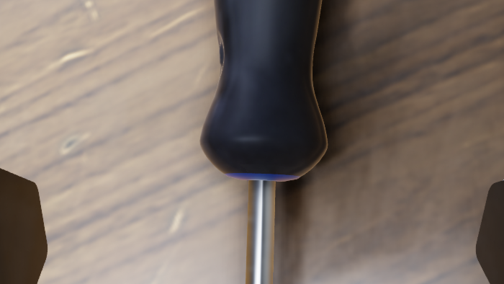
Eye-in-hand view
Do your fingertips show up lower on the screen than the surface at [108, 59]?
Yes.

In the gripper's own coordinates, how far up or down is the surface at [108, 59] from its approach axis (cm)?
1.8 cm down.

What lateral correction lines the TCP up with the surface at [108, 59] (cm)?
3.7 cm left.

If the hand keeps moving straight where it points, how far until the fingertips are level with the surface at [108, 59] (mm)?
90 mm.

